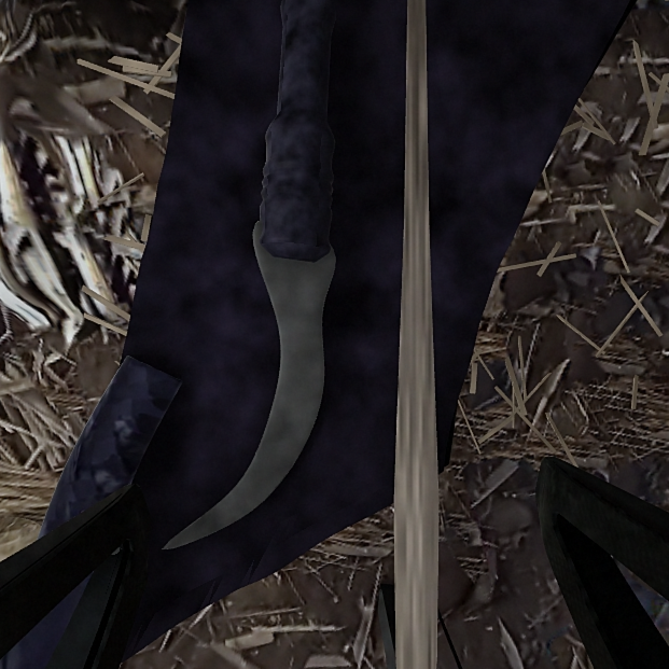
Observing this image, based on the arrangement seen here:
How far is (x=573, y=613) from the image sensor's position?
0.080m

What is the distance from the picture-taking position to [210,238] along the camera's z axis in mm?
237

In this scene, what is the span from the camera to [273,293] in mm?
207

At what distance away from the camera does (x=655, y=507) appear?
0.068 m

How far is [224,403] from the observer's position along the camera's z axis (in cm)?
23.5

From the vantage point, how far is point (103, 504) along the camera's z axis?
3.31 inches

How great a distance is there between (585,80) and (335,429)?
26.3 centimetres

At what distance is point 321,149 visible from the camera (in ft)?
0.651

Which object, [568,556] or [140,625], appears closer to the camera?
[568,556]

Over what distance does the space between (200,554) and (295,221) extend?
0.605 feet

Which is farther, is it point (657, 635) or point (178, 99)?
point (178, 99)

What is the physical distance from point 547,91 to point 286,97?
0.164 metres

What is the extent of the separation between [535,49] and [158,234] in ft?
0.821

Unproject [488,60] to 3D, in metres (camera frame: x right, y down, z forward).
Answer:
(0.093, -0.164, 0.234)

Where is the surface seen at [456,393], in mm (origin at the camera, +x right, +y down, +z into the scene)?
(71, 34, 225)

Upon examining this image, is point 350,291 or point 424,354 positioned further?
point 350,291

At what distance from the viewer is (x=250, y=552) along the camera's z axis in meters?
0.206

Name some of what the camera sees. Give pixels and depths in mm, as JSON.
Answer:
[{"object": "long wooden stick", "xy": [418, 644], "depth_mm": 194}, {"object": "curved blade", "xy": [297, 270], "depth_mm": 212}]
